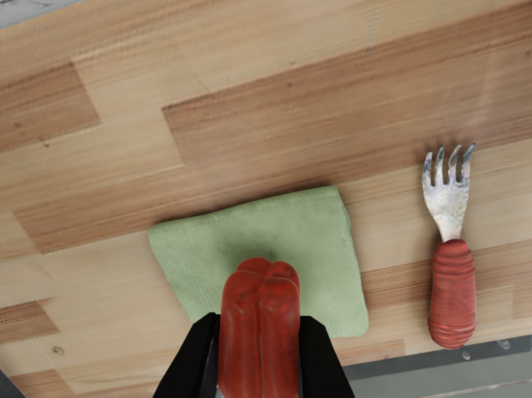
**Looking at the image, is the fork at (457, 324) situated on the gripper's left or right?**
Confirmed: right.

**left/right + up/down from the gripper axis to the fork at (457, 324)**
Shift 10.8 centimeters right and 1.7 centimeters down.

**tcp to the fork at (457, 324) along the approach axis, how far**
Something like 1.7 centimeters.

